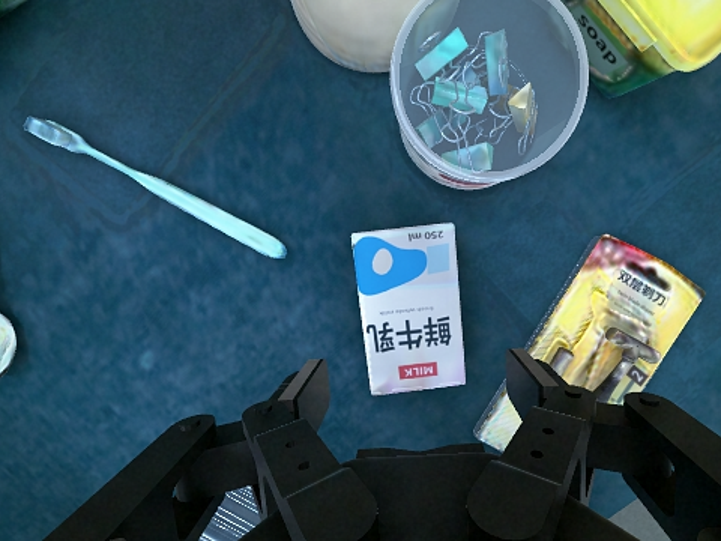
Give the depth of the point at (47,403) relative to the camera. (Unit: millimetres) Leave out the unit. 303
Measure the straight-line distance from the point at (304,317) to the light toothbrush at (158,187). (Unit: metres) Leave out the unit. 0.135
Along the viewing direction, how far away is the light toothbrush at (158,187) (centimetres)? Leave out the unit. 25.9
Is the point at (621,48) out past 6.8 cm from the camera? yes
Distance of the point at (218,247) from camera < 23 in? yes
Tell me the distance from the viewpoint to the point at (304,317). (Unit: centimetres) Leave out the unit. 26.4
